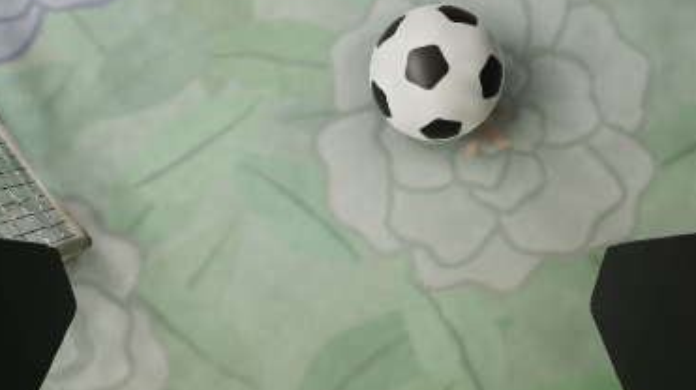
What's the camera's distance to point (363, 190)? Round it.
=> 0.19m
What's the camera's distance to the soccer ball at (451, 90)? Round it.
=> 0.16m
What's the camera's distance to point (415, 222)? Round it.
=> 0.19m
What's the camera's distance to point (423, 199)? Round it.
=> 0.19m
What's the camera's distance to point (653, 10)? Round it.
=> 0.20m
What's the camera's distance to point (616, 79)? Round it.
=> 0.19m
